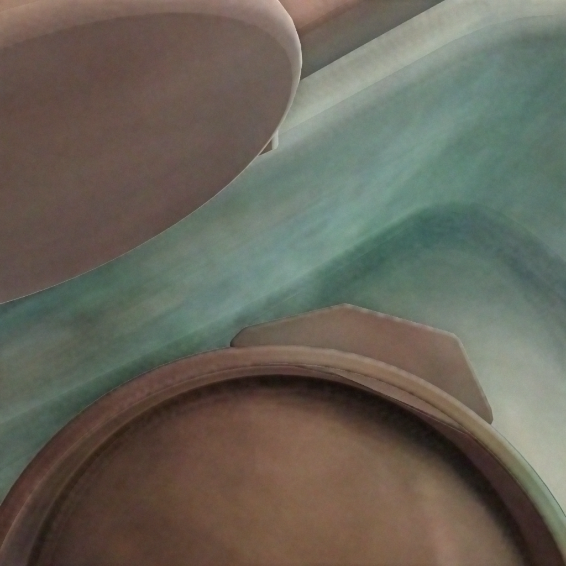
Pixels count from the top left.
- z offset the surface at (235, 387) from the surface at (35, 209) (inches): 2
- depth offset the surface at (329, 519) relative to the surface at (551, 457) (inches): -2
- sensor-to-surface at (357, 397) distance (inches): 3
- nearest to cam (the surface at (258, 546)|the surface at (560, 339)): surface at (258, 546)
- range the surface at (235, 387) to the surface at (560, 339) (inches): 3
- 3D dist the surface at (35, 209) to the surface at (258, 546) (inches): 2
